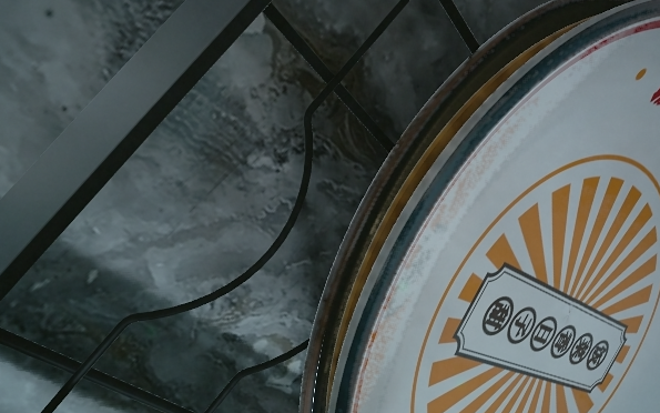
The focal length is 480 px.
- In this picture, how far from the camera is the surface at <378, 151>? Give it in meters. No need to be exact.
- 0.16 m
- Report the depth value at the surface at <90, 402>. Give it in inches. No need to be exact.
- 5 in
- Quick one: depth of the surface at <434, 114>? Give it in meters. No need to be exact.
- 0.11 m
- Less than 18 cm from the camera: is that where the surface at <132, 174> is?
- yes
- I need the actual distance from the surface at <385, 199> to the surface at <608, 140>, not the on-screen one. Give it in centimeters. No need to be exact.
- 7 cm
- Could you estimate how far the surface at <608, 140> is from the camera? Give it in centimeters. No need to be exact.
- 13 cm
